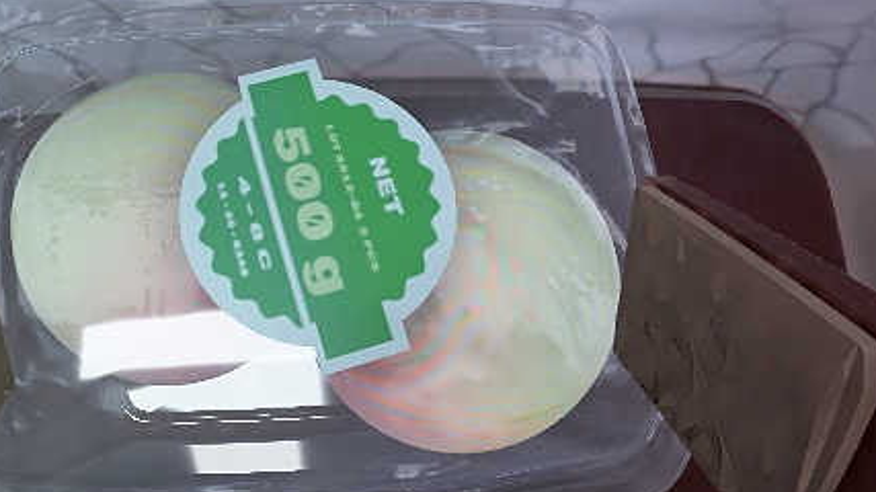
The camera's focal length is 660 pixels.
Does the green round label surpass 2 centimetres in width? Answer yes or no.
Yes.

What is the depth value of the green round label? Answer in a sentence.
It's 11.9 centimetres away.

